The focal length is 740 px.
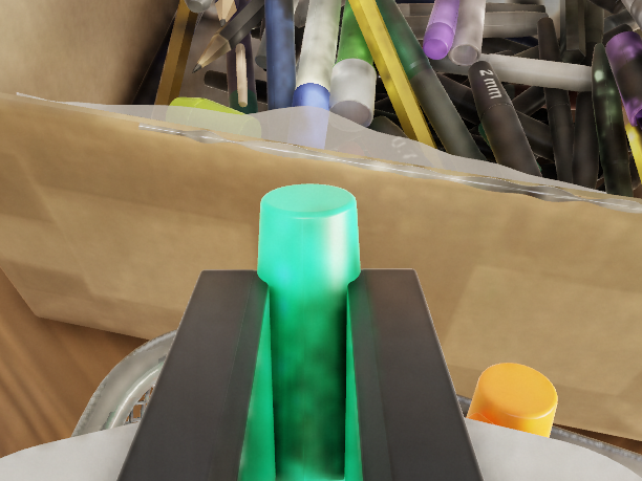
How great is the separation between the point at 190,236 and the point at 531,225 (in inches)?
2.89

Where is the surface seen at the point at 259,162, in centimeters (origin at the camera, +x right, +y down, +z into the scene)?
(-1.1, -1.4, 13.6)

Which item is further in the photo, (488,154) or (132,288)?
(488,154)

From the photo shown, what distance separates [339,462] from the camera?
0.075 metres

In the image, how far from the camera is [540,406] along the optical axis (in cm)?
8.6

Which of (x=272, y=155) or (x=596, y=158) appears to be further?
(x=596, y=158)

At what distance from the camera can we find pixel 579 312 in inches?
6.28

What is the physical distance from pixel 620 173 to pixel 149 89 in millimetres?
160

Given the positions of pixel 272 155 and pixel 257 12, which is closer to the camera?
pixel 272 155

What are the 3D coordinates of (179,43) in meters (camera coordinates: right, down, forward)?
(-0.047, -0.066, 0.248)

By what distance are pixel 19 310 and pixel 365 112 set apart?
0.408 feet

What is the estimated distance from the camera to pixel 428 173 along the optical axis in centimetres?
12.9

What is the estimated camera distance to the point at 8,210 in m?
0.172

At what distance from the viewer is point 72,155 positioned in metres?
0.146

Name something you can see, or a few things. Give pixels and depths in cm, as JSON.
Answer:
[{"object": "yellow pencil", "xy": [407, 107], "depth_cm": 22.3}]

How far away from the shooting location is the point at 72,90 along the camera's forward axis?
0.221 metres

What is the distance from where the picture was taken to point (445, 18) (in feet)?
0.745

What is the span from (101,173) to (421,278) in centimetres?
7.0
